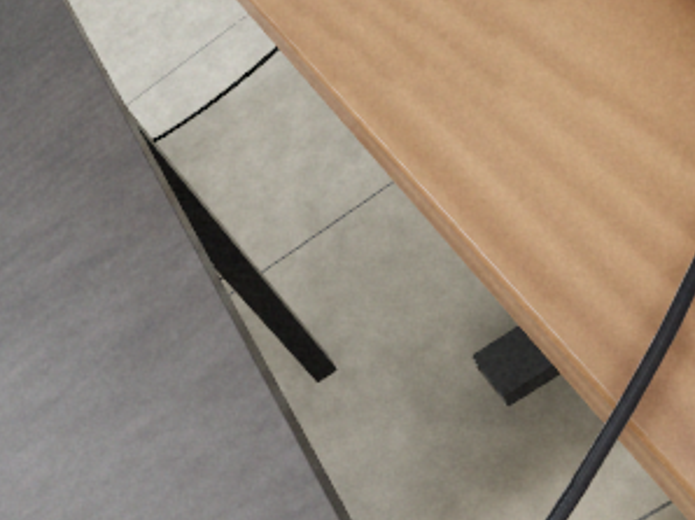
Find the depth of the spot at pixel (283, 103).
A) 1.430 metres B) 2.341 metres
A

Find the depth of the spot at pixel (572, 264).
A) 0.370 metres B) 0.228 metres
B

Find the depth of the spot at pixel (521, 73).
A) 1.231 metres B) 0.272 metres C) 0.579 metres D) 2.615 metres
B

Find the depth of the spot at pixel (243, 413).
A) 0.466 metres B) 0.236 metres
B

Find the depth of the spot at pixel (255, 213).
A) 3.236 metres B) 1.309 metres C) 2.058 metres D) 0.833 metres
B

Find the depth of the spot at pixel (332, 141).
A) 2.625 metres B) 5.153 metres C) 1.337 metres
C

what is distance between the spot at pixel (304, 294) and the spot at pixel (572, 264)
A) 1.906 metres B) 2.678 metres C) 1.357 metres D) 0.966 metres
D

